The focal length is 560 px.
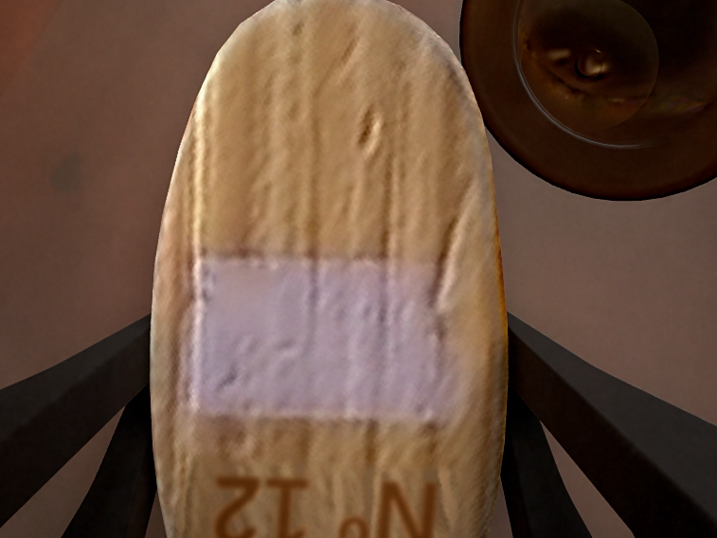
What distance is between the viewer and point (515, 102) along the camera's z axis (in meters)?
0.146

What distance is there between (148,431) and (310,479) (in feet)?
0.102

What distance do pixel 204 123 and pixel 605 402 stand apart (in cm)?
7.4

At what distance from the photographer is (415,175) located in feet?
0.303

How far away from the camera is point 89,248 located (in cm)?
14.3

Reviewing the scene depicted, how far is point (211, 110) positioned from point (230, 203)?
1.6 cm

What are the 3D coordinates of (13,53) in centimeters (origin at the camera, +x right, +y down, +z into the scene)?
(-8.5, -5.3, 13.6)

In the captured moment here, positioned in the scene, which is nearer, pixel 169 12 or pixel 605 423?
pixel 605 423

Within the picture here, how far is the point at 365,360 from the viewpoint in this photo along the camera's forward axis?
0.093 meters

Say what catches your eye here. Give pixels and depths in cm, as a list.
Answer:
- wooden oval scrub brush (314, 159): 9.2 cm

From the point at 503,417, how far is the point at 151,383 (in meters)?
0.062

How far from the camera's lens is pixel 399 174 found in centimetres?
9.2

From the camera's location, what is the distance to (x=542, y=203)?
0.481 ft

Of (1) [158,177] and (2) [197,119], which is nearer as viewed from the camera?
(2) [197,119]

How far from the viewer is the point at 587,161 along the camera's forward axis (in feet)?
0.478

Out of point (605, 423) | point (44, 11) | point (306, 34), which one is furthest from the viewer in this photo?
point (44, 11)

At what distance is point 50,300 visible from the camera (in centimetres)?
14.4

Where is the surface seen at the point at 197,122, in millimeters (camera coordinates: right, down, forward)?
(-27, -25, 93)
